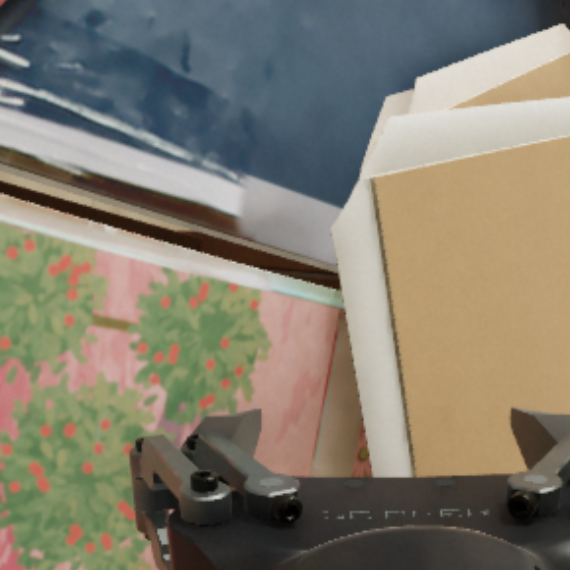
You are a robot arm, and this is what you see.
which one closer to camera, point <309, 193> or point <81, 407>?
point <81, 407>
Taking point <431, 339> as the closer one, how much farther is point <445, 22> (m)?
0.074
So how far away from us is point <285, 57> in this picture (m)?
0.246
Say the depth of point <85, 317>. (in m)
0.207
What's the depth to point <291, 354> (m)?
0.259
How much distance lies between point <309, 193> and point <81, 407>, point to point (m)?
0.121
